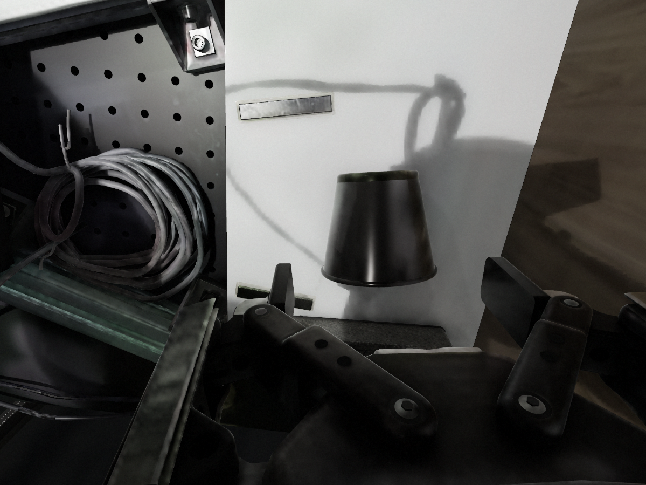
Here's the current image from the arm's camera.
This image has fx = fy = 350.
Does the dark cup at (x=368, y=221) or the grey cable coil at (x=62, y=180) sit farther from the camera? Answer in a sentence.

It would be the grey cable coil.

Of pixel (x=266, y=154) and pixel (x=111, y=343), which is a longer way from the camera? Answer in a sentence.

Pixel (x=111, y=343), it's more distant.

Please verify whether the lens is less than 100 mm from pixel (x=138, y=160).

no

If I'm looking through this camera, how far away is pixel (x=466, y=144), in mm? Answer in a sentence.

I'd estimate 228 mm.

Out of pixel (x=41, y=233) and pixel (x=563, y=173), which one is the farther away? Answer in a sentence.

It would be pixel (x=563, y=173).

